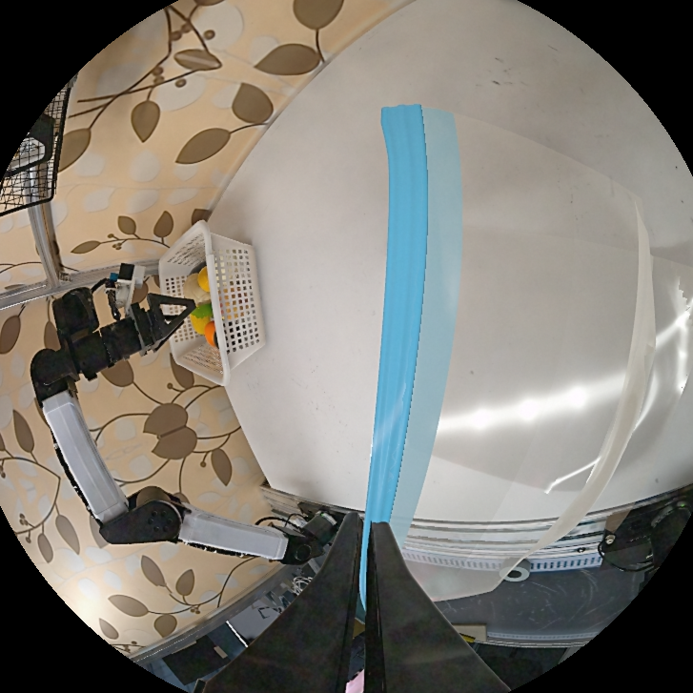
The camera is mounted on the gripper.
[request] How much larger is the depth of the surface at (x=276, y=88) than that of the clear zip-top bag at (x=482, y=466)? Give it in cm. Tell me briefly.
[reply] 20.6 cm, approximately.
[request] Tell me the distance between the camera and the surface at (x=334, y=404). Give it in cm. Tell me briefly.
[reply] I'd say 39.0 cm.
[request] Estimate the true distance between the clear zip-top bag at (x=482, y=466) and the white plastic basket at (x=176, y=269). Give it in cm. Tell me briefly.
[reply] Estimated: 69.7 cm.
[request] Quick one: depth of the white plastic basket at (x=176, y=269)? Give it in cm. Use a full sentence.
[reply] The camera is 54.0 cm from the white plastic basket at (x=176, y=269).
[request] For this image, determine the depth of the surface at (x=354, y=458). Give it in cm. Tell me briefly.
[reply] Estimated at 39.5 cm.
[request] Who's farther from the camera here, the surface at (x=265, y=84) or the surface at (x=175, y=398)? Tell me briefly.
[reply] It's the surface at (x=175, y=398).
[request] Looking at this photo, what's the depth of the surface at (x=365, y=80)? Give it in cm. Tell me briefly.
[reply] Somewhere near 21.4 cm.
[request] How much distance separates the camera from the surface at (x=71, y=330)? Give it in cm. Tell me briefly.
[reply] The camera is 22.3 cm from the surface at (x=71, y=330).
